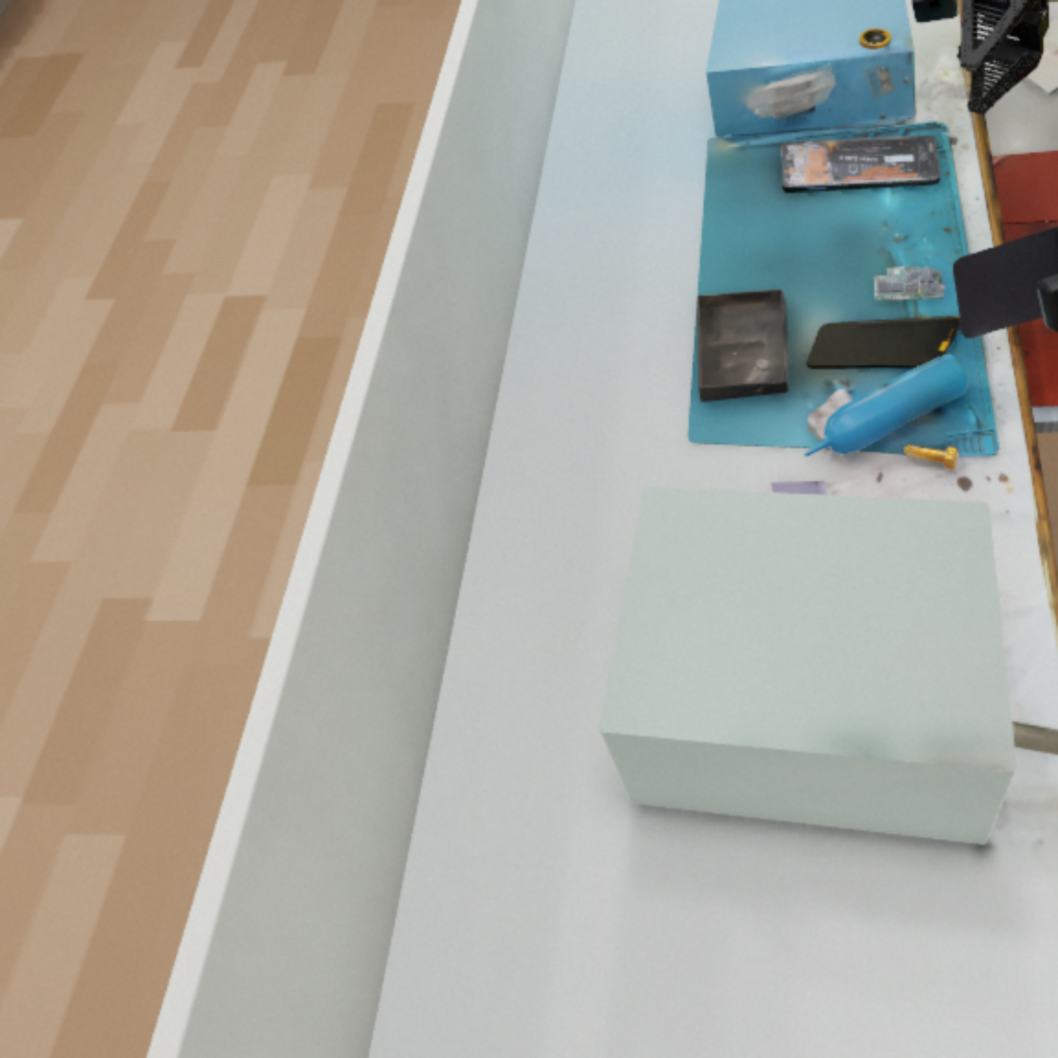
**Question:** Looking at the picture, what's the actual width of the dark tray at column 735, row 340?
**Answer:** 8.6 cm

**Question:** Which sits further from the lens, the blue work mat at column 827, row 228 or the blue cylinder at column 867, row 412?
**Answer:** the blue work mat

